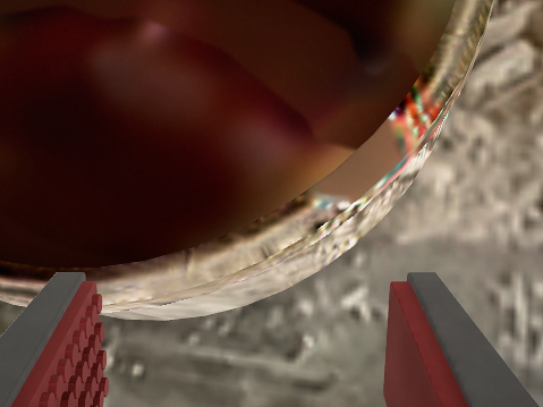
Input: Does the hand's line of travel pass the spot at pixel (135, 121) at a distance of 20 millimeters or less? Write 1 for yes and 0 for no.
Output: 0
Input: Does the hand's line of travel pass the spot at pixel (143, 104) at a distance of 17 millimeters or less? Write 1 for yes and 0 for no.
Output: 0
Input: Does the hand's line of travel pass the spot at pixel (415, 153) at a distance of 20 millimeters or less? Write 1 for yes and 0 for no.
Output: 0
Input: From the fingertips, how far forward (along the gripper axis) is the spot at pixel (143, 104)?
Output: 92 millimeters
